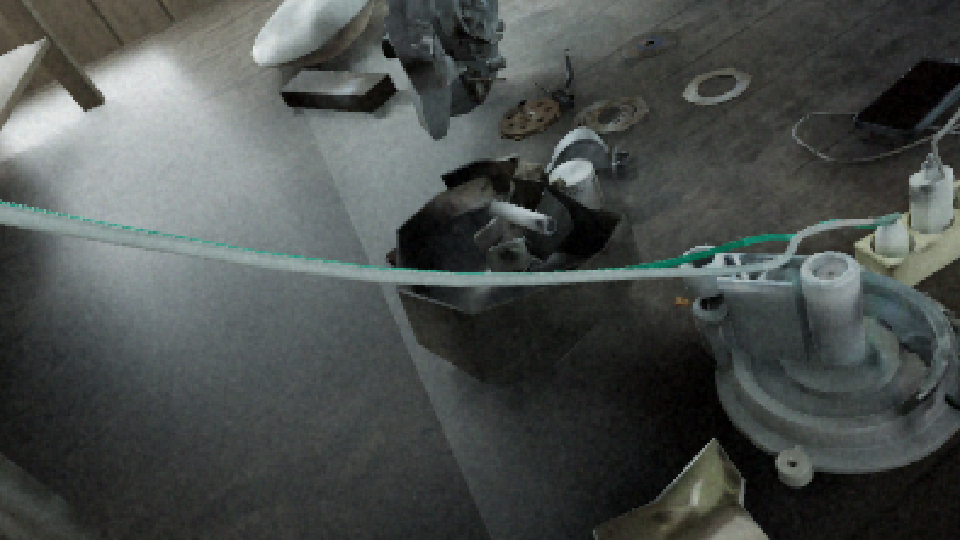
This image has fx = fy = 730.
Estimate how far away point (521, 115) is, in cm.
117.6
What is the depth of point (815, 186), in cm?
84.0
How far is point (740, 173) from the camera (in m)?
0.904
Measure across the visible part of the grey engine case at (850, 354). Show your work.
Actual size ≈ 15.6 cm
Opposite edges: (831, 253), (874, 471)
Apparent size = √((874 − 831)² + (471 − 253)²) = 222 px
